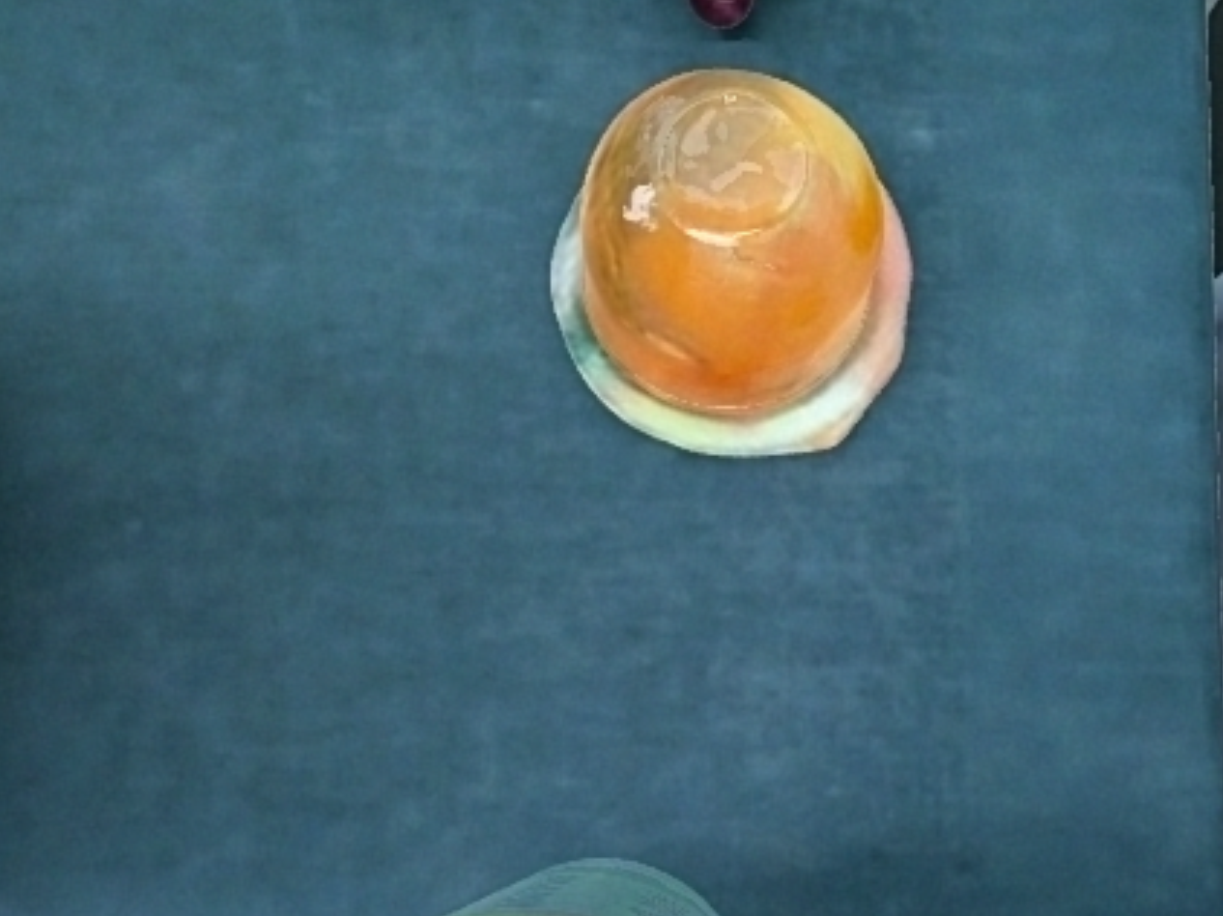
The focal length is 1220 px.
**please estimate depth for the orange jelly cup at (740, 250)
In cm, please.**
25.7 centimetres

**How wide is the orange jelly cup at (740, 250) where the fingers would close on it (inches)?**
3.5 inches

